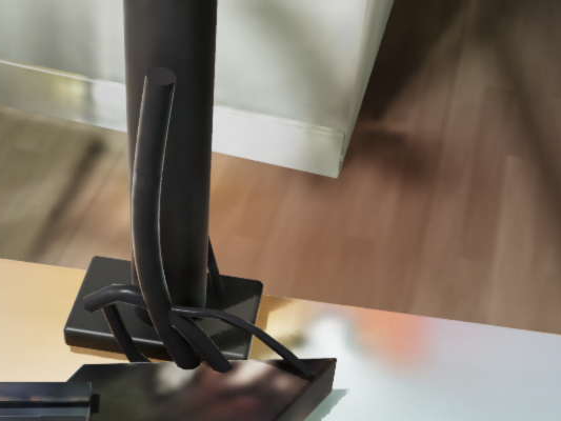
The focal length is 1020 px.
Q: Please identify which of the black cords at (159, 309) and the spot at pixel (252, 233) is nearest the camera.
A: The black cords at (159, 309)
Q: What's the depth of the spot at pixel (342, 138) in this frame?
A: 1.84 m
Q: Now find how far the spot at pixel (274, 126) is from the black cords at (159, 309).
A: 1.48 m
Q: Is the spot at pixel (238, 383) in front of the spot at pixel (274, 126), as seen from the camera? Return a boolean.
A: True
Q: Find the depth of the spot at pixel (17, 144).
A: 1.90 m
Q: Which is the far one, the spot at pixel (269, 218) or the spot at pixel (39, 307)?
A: The spot at pixel (269, 218)
